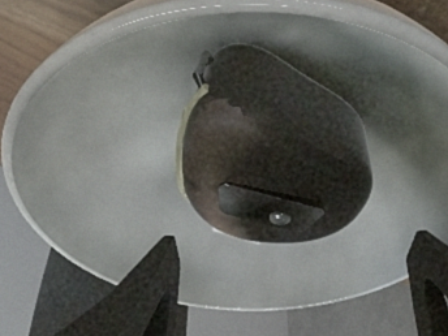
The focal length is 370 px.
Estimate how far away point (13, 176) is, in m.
0.082
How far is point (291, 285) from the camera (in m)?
0.155
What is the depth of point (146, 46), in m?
0.104
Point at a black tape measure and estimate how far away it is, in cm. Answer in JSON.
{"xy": [278, 121], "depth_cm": 9.7}
